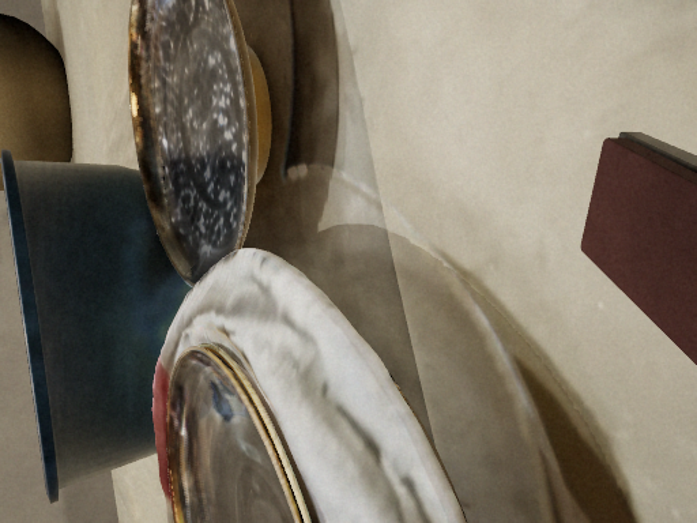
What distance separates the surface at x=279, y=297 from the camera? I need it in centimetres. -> 33.4 cm
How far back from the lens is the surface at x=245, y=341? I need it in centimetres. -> 33.8 cm
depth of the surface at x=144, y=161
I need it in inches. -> 25.4 in
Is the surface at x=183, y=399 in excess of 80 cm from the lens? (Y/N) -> N
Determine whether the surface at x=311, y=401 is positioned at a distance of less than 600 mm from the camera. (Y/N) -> Y
